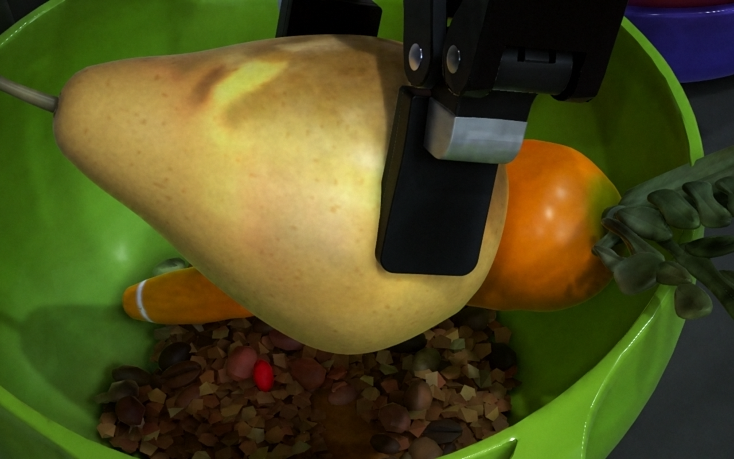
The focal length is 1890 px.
**Question:** Check whether the spot at pixel (33, 96) lies at a greater depth than the coffee bean located at (182, 376).
**Answer:** no

**Question:** Determine whether the spot at pixel (671, 349) or the spot at pixel (425, 10) is closer to the camera.
**Answer:** the spot at pixel (425, 10)

**Question:** Depth reading at the spot at pixel (252, 125)? Measure in millimetres.
**Answer:** 371 mm

